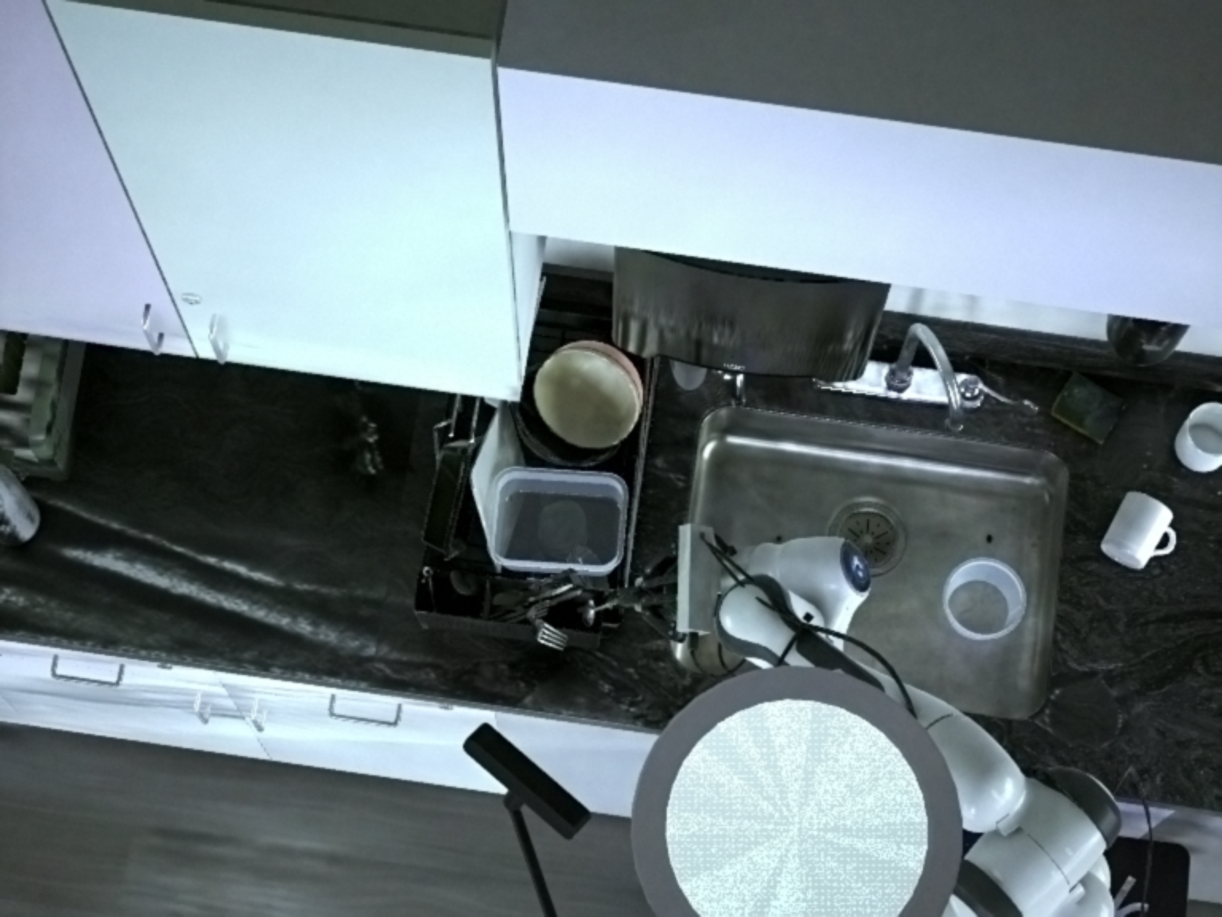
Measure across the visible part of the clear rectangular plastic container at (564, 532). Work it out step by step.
Real size ≈ 17.9 cm
Edges: (490, 516), (625, 525)
Size in pixels = √((625 - 490)² + (525 - 516)²) = 135 px
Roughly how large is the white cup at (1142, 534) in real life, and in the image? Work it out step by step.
Real size ≈ 10.3 cm
Edges: (1126, 566), (1159, 502)
Size in pixels = √((1159 - 1126)² + (566 - 502)²) = 72 px
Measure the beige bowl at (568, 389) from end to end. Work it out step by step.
Real size ≈ 14.6 cm
Edges: (548, 359), (625, 436)
Size in pixels = √((625 - 548)² + (436 - 359)²) = 109 px
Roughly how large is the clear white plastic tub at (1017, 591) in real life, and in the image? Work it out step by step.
Real size ≈ 12.4 cm
Edges: (943, 598), (1026, 598)
Size in pixels = 1026 - 943 = 83 px
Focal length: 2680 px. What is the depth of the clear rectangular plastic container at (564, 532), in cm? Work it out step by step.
Distance from the camera = focal length · real size / size in pixels = 2680 · 17.9 / 135 = 355.3 cm
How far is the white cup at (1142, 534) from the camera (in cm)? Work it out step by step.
Distance from the camera = focal length · real size / size in pixels = 2680 · 10.3 / 72 = 383.4 cm
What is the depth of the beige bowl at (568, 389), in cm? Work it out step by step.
Distance from the camera = focal length · real size / size in pixels = 2680 · 14.6 / 109 = 359.0 cm
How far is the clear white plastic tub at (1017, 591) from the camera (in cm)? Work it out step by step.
Distance from the camera = focal length · real size / size in pixels = 2680 · 12.4 / 83 = 400.4 cm
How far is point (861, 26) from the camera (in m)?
2.388
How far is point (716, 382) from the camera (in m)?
3.797
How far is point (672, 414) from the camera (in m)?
3.783
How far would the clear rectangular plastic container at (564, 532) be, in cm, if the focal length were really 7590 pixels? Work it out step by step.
Distance from the camera = focal length · real size / size in pixels = 7590 · 17.9 / 135 = 1006.4 cm
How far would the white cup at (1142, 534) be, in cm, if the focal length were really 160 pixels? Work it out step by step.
Distance from the camera = focal length · real size / size in pixels = 160 · 10.3 / 72 = 22.9 cm
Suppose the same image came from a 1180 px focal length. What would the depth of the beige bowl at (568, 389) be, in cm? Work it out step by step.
Distance from the camera = focal length · real size / size in pixels = 1180 · 14.6 / 109 = 158.1 cm
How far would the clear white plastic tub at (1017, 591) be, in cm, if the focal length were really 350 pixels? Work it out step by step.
Distance from the camera = focal length · real size / size in pixels = 350 · 12.4 / 83 = 52.3 cm
